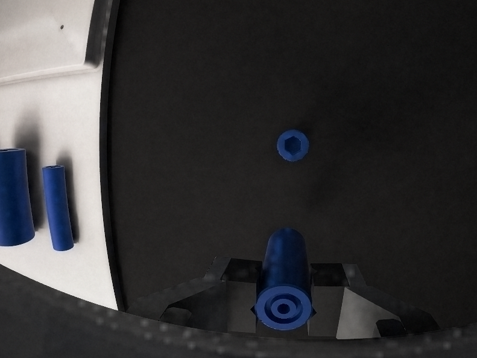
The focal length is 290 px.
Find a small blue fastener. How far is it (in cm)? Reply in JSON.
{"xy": [298, 144], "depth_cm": 11.6}
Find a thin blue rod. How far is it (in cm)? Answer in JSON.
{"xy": [58, 233], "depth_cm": 12.9}
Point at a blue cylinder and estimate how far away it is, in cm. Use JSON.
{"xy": [291, 269], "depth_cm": 8.0}
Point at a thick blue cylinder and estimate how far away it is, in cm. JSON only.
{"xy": [0, 198], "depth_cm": 11.3}
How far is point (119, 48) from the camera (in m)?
0.139
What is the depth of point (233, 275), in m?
0.074
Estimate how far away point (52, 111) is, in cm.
13.7
